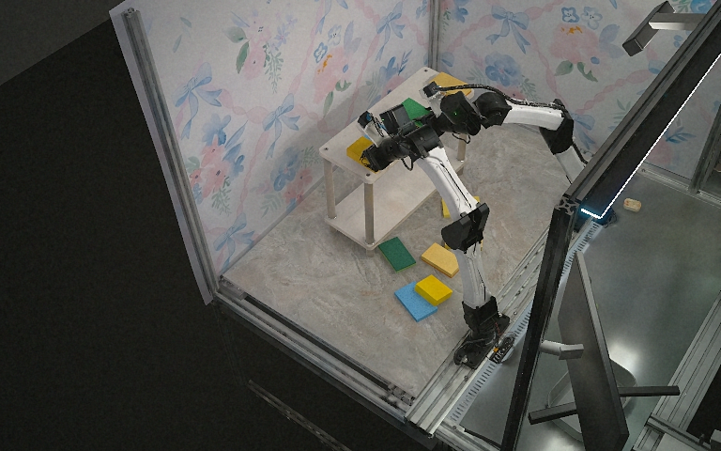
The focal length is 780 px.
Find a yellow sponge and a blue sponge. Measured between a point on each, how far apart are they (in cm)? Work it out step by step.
Yellow sponge: pixel (435, 286), depth ≈ 227.8 cm
Blue sponge: pixel (411, 303), depth ≈ 226.1 cm
Offset across the image ≈ 8.4 cm
Depth offset = 227.8 − 226.1 = 1.7 cm
Total distance = √(offset across the image² + depth offset²) = √(8.4² + 1.7²) = 8.6 cm
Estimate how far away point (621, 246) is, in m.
2.39
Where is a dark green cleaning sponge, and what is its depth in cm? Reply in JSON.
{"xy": [403, 256], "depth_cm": 237.0}
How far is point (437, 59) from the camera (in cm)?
292.2
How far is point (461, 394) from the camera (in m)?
2.08
